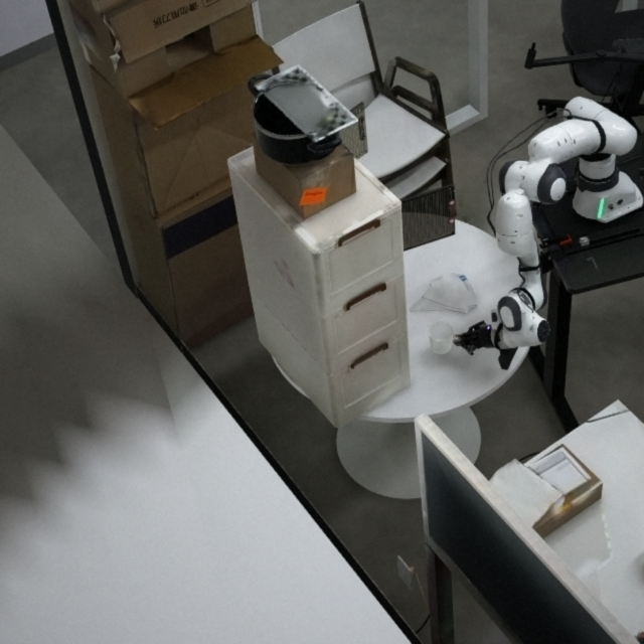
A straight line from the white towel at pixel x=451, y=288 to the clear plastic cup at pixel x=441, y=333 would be 0.20 m long.
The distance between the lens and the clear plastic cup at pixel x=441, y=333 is 4.74 m.
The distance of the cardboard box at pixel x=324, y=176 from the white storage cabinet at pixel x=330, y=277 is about 0.29 m.
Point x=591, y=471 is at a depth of 4.29 m.
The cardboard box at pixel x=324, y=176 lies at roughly 3.98 m from the camera.
